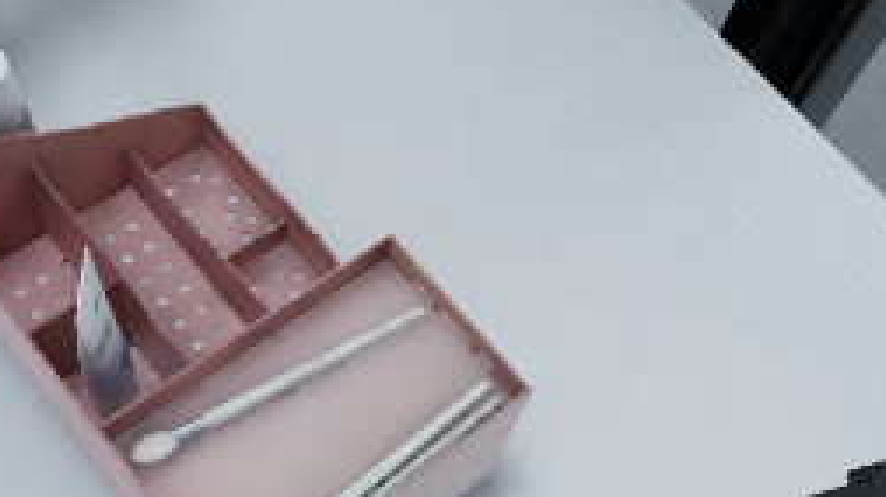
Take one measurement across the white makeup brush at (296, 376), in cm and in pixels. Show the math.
Real span ≈ 14.4 cm
Opposite edges: (133, 458), (423, 313)
Span in the image = sqrt((423 - 133)^2 + (458 - 313)^2) = 324 px
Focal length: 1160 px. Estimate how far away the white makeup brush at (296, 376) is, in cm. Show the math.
Depth = focal length * real span / span in the image = 1160 * 14.4 / 324 = 51.6 cm
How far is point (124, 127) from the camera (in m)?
0.609
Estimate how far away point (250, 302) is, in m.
0.599
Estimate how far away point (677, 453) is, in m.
0.631
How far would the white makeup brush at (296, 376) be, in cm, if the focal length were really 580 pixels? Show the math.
Depth = focal length * real span / span in the image = 580 * 14.4 / 324 = 25.8 cm
